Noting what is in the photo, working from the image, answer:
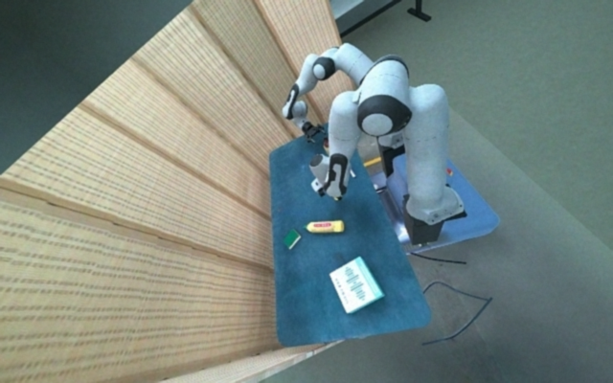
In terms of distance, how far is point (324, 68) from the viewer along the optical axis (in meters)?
0.902

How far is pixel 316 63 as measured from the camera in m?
0.906

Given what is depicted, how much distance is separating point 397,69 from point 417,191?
0.353m

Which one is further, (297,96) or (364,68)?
(297,96)

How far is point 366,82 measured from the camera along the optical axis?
1.494ft

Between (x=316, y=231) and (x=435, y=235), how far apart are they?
669 mm

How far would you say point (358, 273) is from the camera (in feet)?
2.646

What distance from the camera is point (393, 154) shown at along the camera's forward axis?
3.941 ft

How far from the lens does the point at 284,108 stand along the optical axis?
4.073ft

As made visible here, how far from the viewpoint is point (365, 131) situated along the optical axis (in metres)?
0.458

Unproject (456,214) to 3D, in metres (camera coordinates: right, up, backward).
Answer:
(0.662, -0.099, -0.817)

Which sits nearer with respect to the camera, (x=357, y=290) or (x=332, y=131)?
(x=332, y=131)

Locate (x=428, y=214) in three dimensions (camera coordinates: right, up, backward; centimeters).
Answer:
(52.9, -10.2, -80.2)

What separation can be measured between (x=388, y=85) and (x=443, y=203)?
618 mm

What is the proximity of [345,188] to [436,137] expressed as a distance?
1.179ft

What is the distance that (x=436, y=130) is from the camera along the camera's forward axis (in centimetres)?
45.8

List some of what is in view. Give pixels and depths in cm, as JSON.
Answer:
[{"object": "yellow squeeze bottle", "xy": [320, 225], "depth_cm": 103.8}]

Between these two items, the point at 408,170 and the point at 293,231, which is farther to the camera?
the point at 293,231
